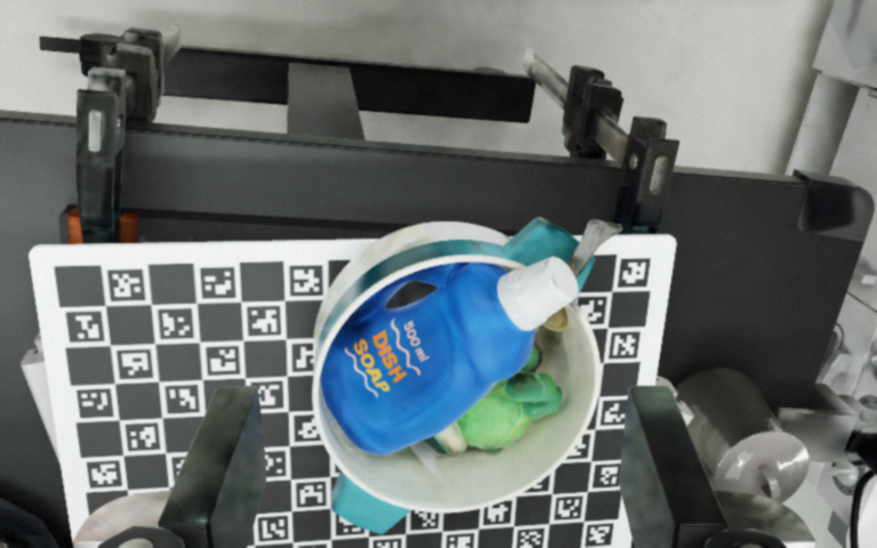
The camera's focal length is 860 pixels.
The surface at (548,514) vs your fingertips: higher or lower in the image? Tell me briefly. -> In the image, the surface at (548,514) appears lower than the fingertips.
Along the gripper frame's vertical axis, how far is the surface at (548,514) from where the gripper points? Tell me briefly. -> Approximately 0.226 m down.
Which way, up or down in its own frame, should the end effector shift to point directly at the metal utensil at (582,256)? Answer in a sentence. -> In the end effector's frame, pointing straight at the metal utensil at (582,256) requires the gripper to move down.
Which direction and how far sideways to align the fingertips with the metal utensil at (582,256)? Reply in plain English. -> 0.057 m to the right to line up with the metal utensil at (582,256).
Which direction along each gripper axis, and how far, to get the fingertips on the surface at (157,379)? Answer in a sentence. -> Measured from the fingertips in the gripper frame, the surface at (157,379) lies 0.135 m to the left, 0.123 m down and 0.219 m forward.
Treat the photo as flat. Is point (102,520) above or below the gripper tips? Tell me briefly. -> In the photo, point (102,520) is below the gripper tips.
